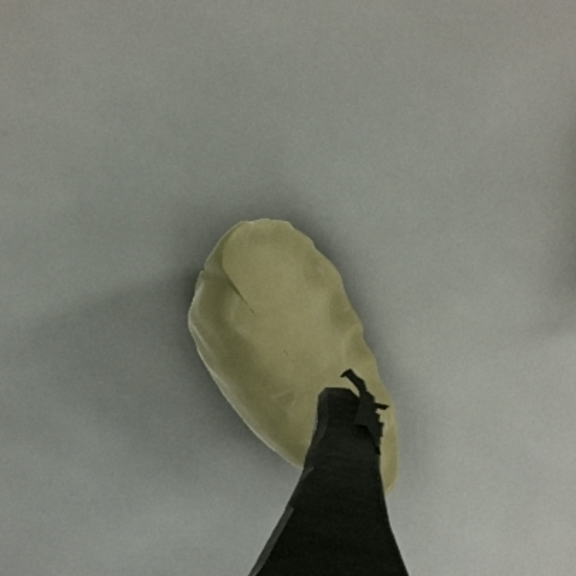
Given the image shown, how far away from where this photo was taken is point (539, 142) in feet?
0.57

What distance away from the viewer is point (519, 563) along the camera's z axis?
0.622ft

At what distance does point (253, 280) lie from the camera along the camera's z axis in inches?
6.02

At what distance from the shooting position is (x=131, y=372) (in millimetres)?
185

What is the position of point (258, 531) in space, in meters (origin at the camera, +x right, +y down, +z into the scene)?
(-0.006, 0.051, 0.190)

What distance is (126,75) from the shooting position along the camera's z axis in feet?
0.57

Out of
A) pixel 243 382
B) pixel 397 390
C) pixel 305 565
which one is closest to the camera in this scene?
pixel 305 565

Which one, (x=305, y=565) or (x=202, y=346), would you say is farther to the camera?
(x=202, y=346)

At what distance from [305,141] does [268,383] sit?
1.90 inches

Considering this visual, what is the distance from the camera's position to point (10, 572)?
194 millimetres

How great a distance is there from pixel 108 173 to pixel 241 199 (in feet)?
0.09

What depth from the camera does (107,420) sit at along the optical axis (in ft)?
0.61

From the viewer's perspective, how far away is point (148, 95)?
17.6 centimetres

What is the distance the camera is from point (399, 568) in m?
0.07

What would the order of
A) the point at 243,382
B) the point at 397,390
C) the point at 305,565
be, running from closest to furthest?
the point at 305,565 → the point at 243,382 → the point at 397,390

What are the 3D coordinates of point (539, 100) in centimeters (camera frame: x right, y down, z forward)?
(4.6, -3.5, 17.4)

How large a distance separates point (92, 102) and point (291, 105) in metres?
0.04

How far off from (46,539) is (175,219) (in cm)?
7.5

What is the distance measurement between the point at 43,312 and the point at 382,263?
6.9cm

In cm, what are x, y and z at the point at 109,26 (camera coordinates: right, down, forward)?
(-3.3, -4.9, 17.4)

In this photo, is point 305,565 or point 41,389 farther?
point 41,389

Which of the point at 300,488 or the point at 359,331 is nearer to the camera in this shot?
the point at 300,488

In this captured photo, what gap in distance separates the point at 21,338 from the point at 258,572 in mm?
124
